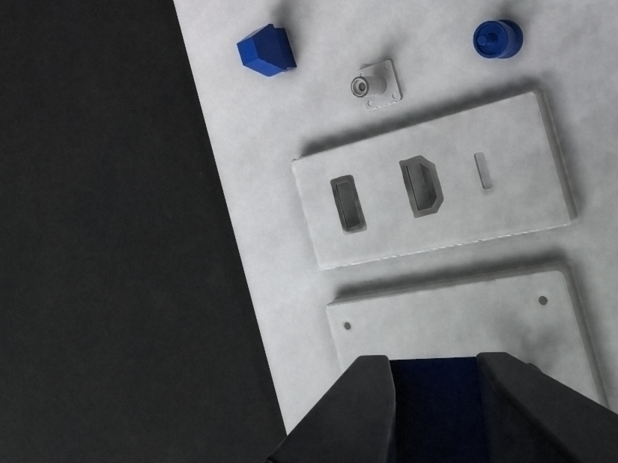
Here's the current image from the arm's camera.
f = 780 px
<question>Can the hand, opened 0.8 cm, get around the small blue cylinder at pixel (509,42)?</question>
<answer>no</answer>
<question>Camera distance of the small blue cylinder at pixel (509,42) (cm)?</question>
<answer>It's about 27.8 cm away.</answer>
